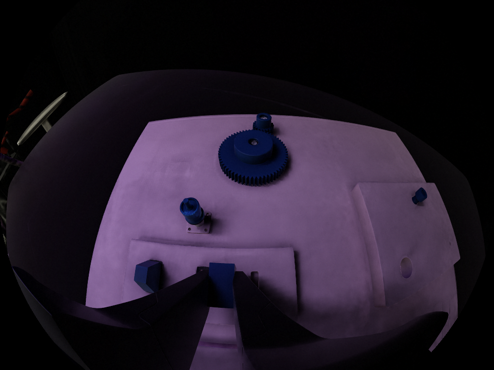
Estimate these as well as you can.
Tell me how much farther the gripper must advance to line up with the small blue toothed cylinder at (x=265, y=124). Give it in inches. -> 3.4in along the approach axis.
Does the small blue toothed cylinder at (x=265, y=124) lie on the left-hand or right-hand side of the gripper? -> Right, I think.
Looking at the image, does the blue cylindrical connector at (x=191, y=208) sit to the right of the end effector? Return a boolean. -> False
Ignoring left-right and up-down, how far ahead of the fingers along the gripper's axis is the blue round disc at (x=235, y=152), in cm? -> The blue round disc at (x=235, y=152): 6.8cm.
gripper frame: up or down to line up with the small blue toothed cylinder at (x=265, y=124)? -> Move the gripper up.
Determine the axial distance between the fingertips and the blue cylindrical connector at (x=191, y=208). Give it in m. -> Looks like 0.025m.
